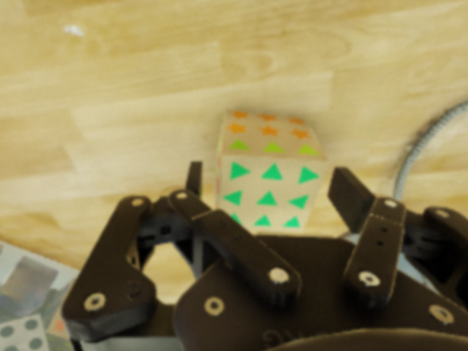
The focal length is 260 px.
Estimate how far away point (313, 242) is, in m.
0.095
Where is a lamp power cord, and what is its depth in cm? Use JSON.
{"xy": [463, 108], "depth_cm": 16.6}
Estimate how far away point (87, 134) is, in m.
0.193
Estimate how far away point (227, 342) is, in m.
0.063
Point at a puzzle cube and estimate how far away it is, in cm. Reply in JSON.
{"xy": [289, 164], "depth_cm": 13.6}
